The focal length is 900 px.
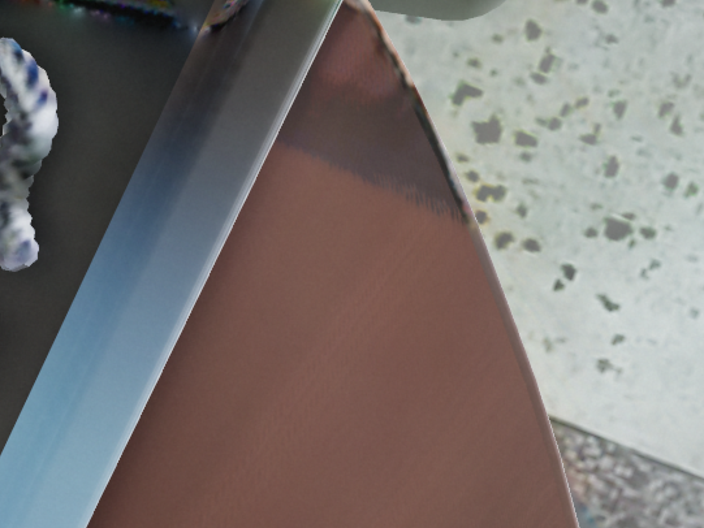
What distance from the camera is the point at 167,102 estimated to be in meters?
0.204

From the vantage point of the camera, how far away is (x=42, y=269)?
0.208m

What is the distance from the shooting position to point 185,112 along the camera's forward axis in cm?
20.1

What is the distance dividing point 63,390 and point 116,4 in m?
0.089

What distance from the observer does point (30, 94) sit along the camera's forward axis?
0.642 feet

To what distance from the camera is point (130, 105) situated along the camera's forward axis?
8.01 inches

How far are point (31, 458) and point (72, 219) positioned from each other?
0.056m

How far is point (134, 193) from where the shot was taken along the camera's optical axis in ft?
0.674

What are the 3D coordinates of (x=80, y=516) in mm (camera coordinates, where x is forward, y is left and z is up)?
(198, 60, -56)

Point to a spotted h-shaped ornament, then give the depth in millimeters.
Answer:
[18, 152], 198 millimeters

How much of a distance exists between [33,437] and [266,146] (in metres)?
0.089

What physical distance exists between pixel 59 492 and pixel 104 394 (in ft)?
0.081

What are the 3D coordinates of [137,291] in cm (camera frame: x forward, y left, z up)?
(19.2, 4.6, -0.6)

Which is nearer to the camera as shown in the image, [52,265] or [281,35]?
[281,35]

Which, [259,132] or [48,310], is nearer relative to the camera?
[259,132]

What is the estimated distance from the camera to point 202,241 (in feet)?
0.627

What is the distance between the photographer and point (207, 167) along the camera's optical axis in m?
0.189
